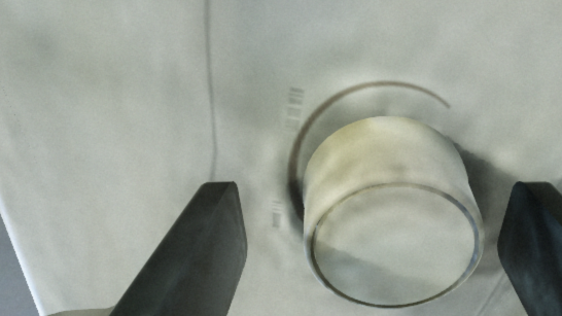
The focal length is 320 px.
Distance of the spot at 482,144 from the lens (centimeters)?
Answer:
6.6 cm
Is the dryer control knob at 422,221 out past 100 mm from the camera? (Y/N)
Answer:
N
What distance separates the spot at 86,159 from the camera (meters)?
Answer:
0.090 m
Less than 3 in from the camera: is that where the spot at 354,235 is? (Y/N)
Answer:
Y
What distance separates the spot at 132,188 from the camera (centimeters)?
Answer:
9.2 cm
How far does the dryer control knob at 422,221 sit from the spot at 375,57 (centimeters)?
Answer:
3.4 cm
